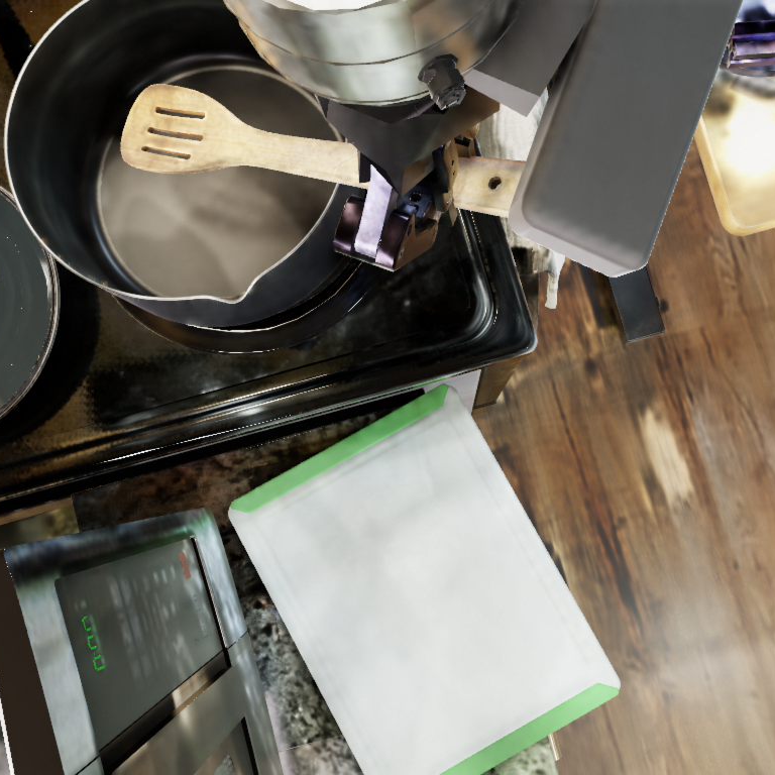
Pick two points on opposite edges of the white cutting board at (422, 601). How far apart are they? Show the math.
True span ≈ 26.7 cm
Opposite edges: (334, 444), (509, 757)
Apparent span = √((509 - 334)² + (757 - 444)²) = 359 px
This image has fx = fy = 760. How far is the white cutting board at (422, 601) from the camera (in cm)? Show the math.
Distance = focal length · true span / apparent span = 760 · 26.7 / 359 = 56.5 cm
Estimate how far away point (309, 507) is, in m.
0.584
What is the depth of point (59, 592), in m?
0.340
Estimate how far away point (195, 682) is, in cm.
44.8
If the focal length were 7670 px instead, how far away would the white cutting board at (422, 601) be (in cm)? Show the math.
Distance = focal length · true span / apparent span = 7670 · 26.7 / 359 = 570.4 cm
